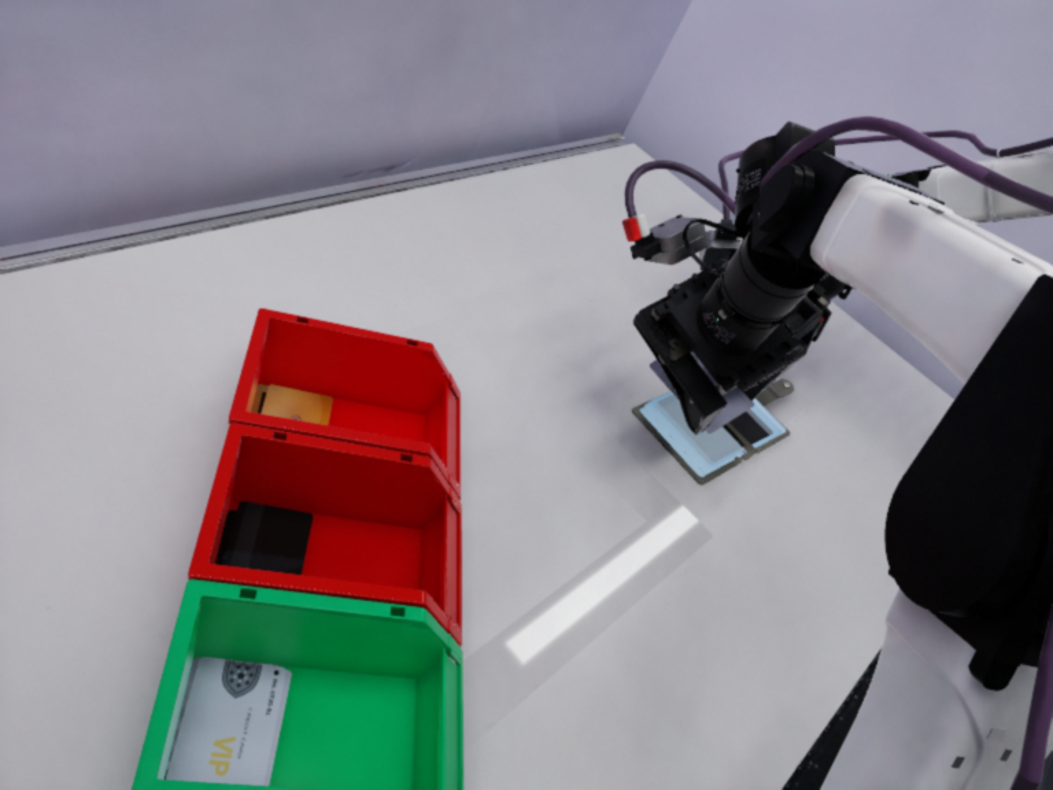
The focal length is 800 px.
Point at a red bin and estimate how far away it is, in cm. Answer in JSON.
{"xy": [390, 412], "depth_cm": 70.4}
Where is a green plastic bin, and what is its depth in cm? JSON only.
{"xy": [399, 686], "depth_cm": 54.1}
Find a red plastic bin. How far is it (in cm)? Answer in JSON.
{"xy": [388, 520], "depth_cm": 62.0}
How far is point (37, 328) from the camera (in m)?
0.64
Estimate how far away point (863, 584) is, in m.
0.76
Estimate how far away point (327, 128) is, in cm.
87.0
